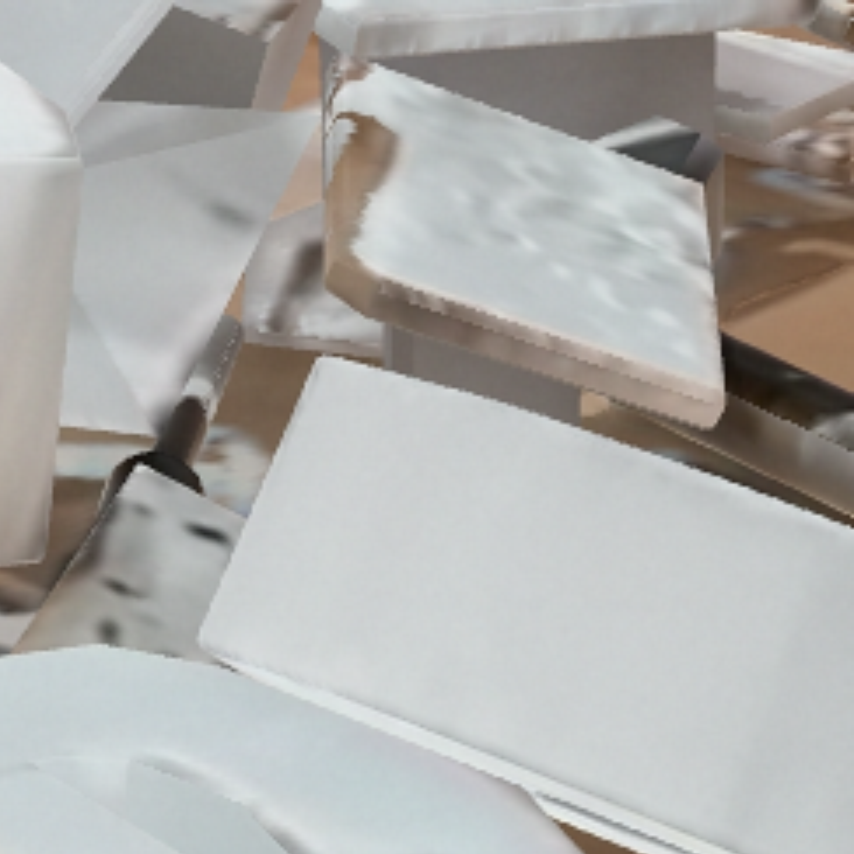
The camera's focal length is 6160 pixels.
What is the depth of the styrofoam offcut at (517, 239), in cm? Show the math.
Physical size ≈ 3.6 cm
Edge pixels: (325, 175), (716, 306)
Size in the image = √((716 - 325)² + (306 - 175)²) = 412 px
Distance from the camera = focal length · physical size / size in the image = 6160 · 3.6 / 412 = 53.8 cm
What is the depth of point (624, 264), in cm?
52.7
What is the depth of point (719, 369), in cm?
51.4
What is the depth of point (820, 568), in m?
0.40
